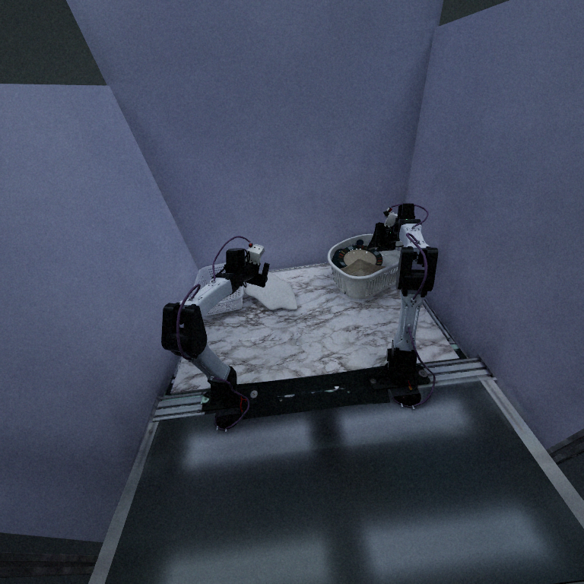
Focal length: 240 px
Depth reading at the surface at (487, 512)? Depth: 22.6 inches.
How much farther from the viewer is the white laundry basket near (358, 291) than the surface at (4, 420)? Looks like 26.0 inches.
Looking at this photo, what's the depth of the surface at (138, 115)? Close to 38.1 inches.
